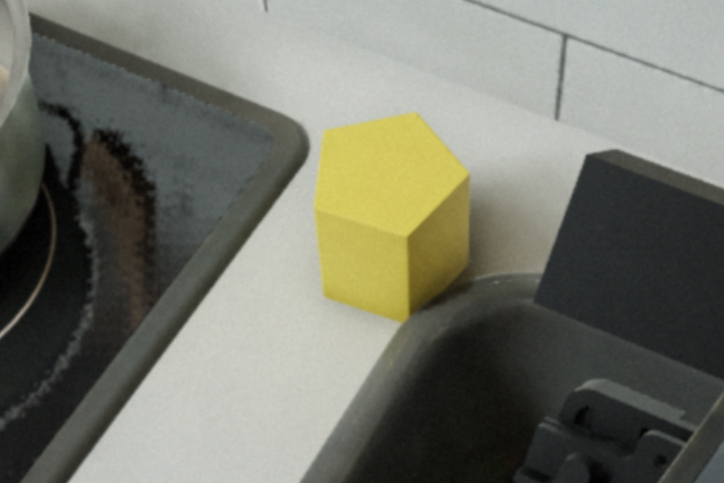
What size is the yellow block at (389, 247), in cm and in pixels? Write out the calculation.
Physical span ~ 5.3 cm
Edge pixels: (388, 319), (393, 116)
Span in pixels = sqrt((393 - 388)**2 + (319 - 116)**2) = 203 px
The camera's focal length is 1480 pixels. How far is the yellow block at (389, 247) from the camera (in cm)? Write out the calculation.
Depth = focal length * physical span / span in pixels = 1480 * 5.3 / 203 = 38.6 cm
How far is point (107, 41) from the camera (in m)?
0.456
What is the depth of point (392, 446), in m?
0.376
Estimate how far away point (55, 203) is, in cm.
41.3
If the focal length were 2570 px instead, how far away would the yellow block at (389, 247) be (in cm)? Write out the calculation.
Depth = focal length * physical span / span in pixels = 2570 * 5.3 / 203 = 67.1 cm
